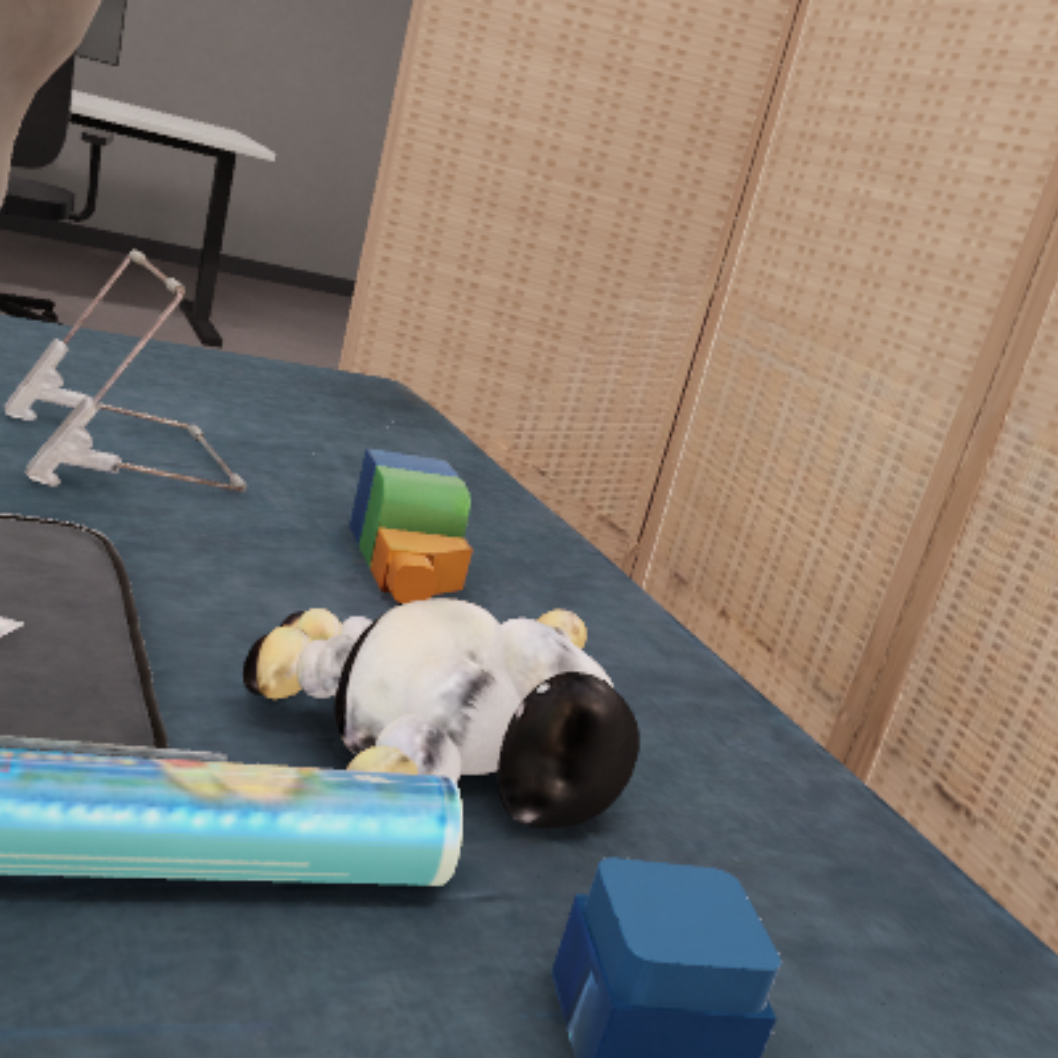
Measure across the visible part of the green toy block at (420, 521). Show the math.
Real size: about 7.0 cm
Edges: (365, 514), (465, 528)
Size in pixels = sqrt((465 - 365)^2 + (528 - 514)^2) = 101 px
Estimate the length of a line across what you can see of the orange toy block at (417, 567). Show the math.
Real size: about 6.5 cm
Edges: (370, 562), (465, 574)
Size in pixels = sqrt((465 - 370)^2 + (574 - 562)^2) = 96 px
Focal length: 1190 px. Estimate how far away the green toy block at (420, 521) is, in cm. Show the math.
Distance = focal length * real size / size in pixels = 1190 * 7.0 / 101 = 82.5 cm
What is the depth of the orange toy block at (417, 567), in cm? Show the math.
Distance = focal length * real size / size in pixels = 1190 * 6.5 / 96 = 80.6 cm
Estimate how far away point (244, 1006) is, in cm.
41.2
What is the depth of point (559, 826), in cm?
56.8
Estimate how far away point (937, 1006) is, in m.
0.519
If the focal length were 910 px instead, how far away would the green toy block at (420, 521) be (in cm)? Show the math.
Distance = focal length * real size / size in pixels = 910 * 7.0 / 101 = 63.1 cm
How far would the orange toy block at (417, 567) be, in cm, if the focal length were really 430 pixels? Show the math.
Distance = focal length * real size / size in pixels = 430 * 6.5 / 96 = 29.1 cm
